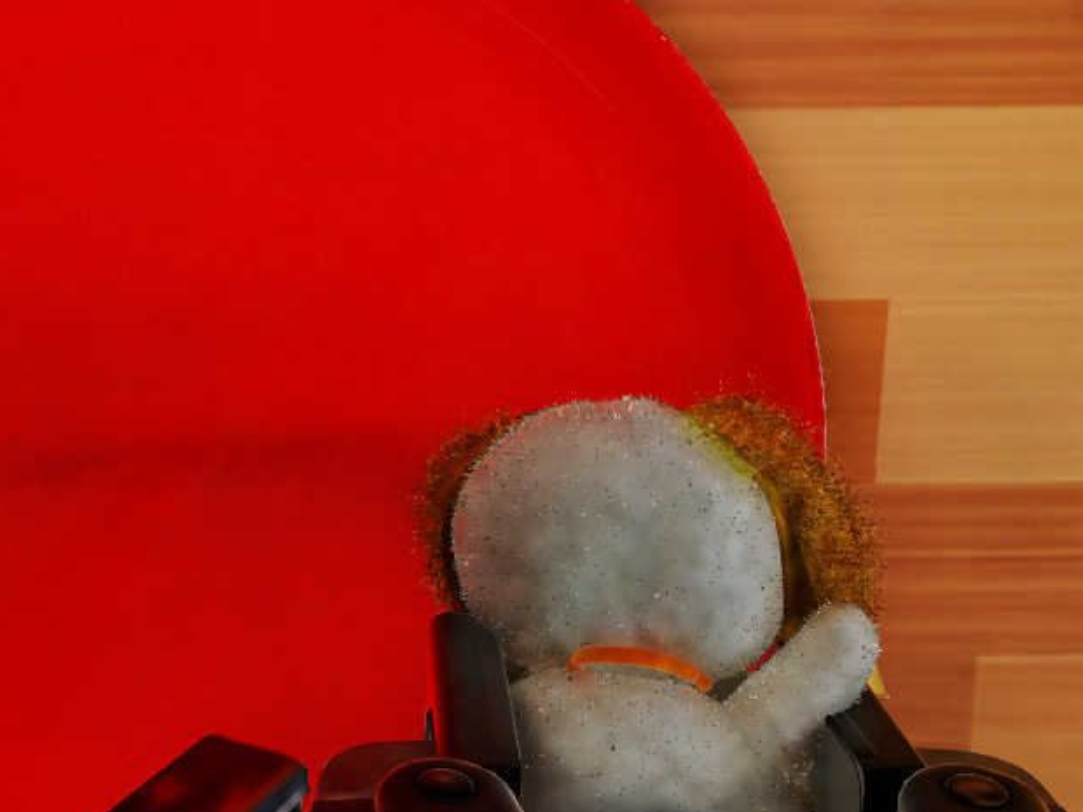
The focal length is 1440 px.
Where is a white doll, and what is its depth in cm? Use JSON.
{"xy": [629, 608], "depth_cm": 14.1}
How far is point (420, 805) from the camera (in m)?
0.117
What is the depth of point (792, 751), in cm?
14.0
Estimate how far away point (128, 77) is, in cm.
21.2
